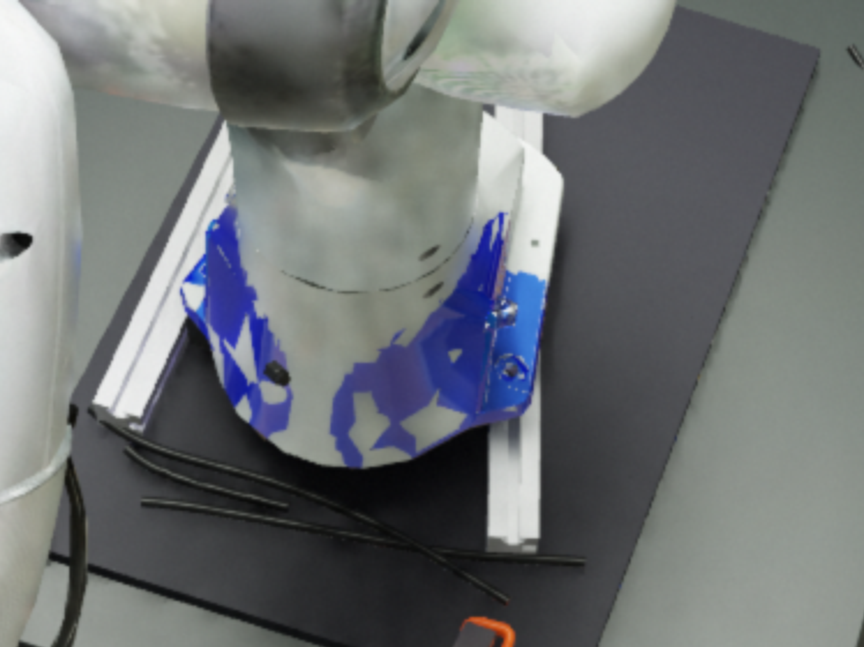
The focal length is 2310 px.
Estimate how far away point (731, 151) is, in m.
1.32
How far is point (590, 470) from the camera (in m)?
1.22
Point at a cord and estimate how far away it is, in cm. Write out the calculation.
Location: (204, 486)
Edges: (122, 452), (288, 512)
Span in pixels = √((288 − 122)² + (512 − 452)²) = 177 px
True span ≈ 9.0 cm
Distance from the camera = focal length × true span ÷ span in pixels = 2310 × 9.0 ÷ 177 = 117.5 cm
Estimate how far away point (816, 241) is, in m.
1.31
